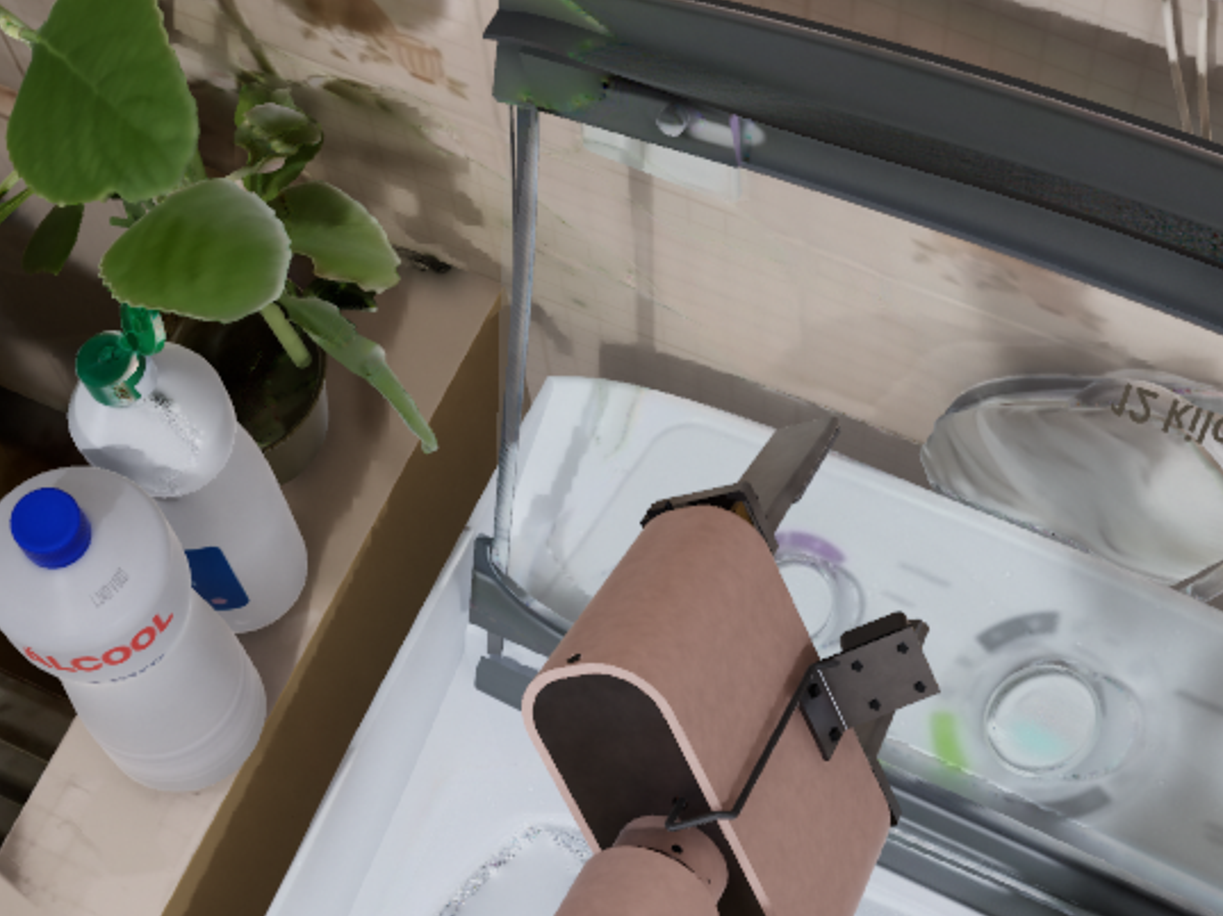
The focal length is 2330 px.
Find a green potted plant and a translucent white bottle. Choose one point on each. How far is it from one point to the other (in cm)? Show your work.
Green potted plant: at (74, 124), depth ≈ 87.5 cm
Translucent white bottle: at (187, 666), depth ≈ 111.1 cm
Difference across the image ≈ 19.5 cm
Depth difference = 111.1 − 87.5 = 23.6 cm
Total distance = √(difference across the image² + depth difference²) = √(19.5² + 23.6²) = 30.6 cm
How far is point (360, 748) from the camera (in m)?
1.20
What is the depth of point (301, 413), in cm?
123.5
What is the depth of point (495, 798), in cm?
124.2
